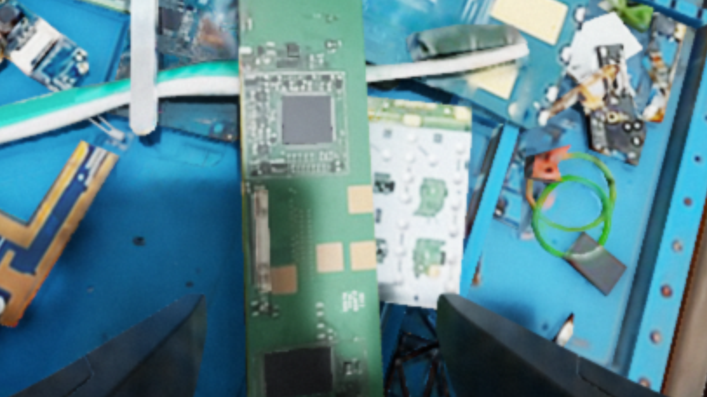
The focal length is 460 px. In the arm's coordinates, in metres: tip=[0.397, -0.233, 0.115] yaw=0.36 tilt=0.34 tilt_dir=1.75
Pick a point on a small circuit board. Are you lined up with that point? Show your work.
Small circuit board: pixel (28, 46)
Spot straight below the gripper: (311, 296)
Offset right in the picture ≈ -0.093 m
Offset up in the picture ≈ 0.079 m
Picture right, in the arm's axes = (cos(yaw), sin(yaw)) = (cos(0.36), sin(0.36)) = (0.936, 0.352)
Picture up, in the arm's axes = (-sin(yaw), cos(yaw)) = (-0.352, 0.936)
Move = offset right × picture right + offset up × picture up = -0.093 × (0.936, 0.352) + 0.079 × (-0.352, 0.936) = (-0.115, 0.041) m
Target = tip + move = (0.397, -0.233) + (-0.115, 0.041) = (0.282, -0.192) m
Distance to move = √((-0.115)² + 0.041²) = 0.122 m
Lined up (within 0.02 m)? 0.122 ≥ 0.02, so no
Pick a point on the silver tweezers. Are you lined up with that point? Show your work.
Silver tweezers: pixel (150, 37)
Spot straight below the gripper: (311, 296)
Offset right in the picture ≈ -0.050 m
Offset up in the picture ≈ 0.078 m
Picture right, in the arm's axes = (cos(yaw), sin(yaw)) = (cos(0.36), sin(0.36)) = (0.936, 0.352)
Picture up, in the arm's axes = (-sin(yaw), cos(yaw)) = (-0.352, 0.936)
Move = offset right × picture right + offset up × picture up = -0.050 × (0.936, 0.352) + 0.078 × (-0.352, 0.936) = (-0.074, 0.055) m
Target = tip + move = (0.397, -0.233) + (-0.074, 0.055) = (0.323, -0.178) m
Distance to move = √((-0.074)² + 0.055²) = 0.092 m
Lined up (within 0.02 m)? 0.092 ≥ 0.02, so no
